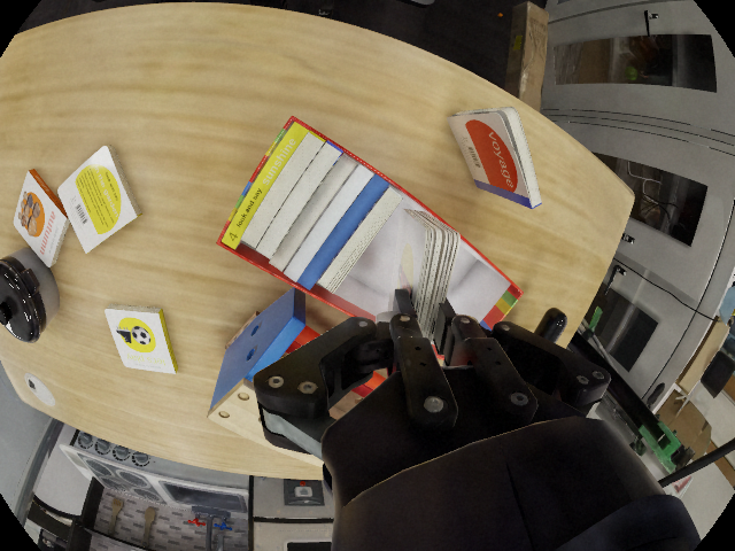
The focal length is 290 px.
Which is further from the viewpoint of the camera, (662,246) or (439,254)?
(662,246)

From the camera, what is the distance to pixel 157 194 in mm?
246

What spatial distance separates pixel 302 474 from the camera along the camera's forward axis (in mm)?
509

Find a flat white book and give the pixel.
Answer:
(113, 208)

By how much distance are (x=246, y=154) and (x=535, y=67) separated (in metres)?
1.322

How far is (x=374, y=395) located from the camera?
0.271ft

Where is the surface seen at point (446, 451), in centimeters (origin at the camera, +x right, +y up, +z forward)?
(1.9, -4.3, 6.1)

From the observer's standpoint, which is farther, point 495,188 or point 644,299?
point 644,299

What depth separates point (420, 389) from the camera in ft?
0.249

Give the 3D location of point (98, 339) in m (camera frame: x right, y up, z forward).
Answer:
(-0.393, -0.093, 0.295)

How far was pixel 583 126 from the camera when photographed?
2.778 ft

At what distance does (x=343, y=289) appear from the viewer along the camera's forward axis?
0.276m

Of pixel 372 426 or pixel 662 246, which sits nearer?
pixel 372 426

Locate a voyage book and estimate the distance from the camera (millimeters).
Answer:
(480, 145), 244 millimeters

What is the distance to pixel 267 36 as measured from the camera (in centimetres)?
20.3

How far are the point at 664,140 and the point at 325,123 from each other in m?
1.049

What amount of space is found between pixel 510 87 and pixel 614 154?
1.788 feet

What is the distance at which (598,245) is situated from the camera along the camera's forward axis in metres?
0.397

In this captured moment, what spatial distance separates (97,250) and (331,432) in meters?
0.373
